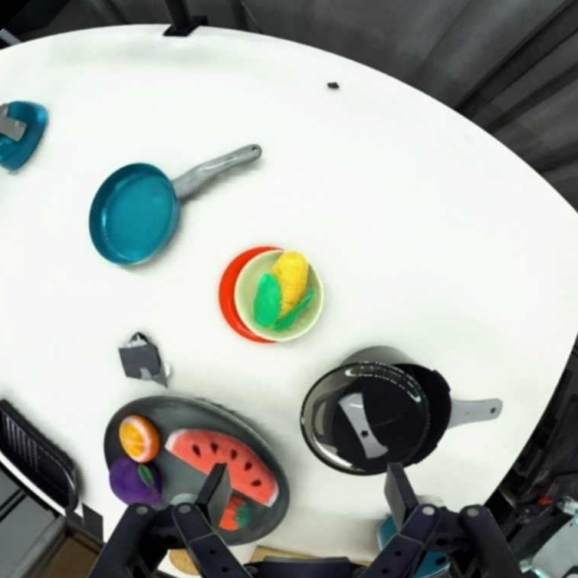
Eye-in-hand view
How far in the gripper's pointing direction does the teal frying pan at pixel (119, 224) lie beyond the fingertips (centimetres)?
14.3 cm
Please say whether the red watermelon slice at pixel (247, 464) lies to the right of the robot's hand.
no
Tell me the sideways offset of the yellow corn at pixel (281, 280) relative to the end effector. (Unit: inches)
0.9 in left
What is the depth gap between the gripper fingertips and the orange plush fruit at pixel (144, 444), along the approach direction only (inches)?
4.4 in
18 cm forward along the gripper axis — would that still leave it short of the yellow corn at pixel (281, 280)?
no
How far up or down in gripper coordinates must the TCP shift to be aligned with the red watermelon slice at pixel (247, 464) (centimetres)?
8.8 cm down
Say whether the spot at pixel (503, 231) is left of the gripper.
no
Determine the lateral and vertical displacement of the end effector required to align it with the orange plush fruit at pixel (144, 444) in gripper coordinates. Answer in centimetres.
18.8 cm left and 7.2 cm down
